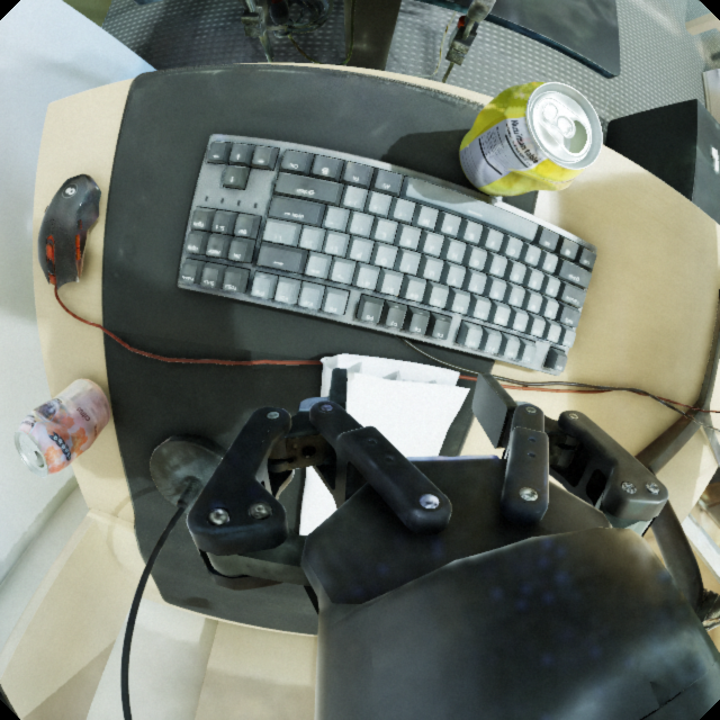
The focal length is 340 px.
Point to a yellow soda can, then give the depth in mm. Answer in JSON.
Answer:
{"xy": [546, 147], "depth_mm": 143}

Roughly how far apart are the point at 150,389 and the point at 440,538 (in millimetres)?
346

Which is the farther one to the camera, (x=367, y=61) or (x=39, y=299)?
(x=367, y=61)

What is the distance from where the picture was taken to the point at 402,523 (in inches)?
2.90

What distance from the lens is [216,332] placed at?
296 mm

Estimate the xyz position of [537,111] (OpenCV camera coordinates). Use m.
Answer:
(0.097, -0.136, 0.134)

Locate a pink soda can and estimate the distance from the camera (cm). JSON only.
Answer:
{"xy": [72, 416], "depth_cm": 26.0}

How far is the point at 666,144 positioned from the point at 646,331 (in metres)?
0.85

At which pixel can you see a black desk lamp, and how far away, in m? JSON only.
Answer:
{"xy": [181, 479], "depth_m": 0.333}

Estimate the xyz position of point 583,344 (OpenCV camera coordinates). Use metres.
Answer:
(0.239, -0.016, 0.312)

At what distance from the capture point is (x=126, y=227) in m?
0.26

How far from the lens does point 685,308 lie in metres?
0.30

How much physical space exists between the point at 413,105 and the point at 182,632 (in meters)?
0.88

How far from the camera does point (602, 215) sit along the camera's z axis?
26.2 cm

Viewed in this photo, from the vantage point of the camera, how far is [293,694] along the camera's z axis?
370 mm

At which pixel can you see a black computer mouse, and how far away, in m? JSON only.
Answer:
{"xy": [69, 225], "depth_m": 0.222}

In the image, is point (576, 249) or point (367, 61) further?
point (367, 61)

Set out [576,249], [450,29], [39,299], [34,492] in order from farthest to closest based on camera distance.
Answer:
[450,29] → [34,492] → [39,299] → [576,249]

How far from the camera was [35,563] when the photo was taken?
43.3 centimetres

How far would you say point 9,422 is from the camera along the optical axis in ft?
1.51

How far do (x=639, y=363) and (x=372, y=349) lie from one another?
1.097 feet
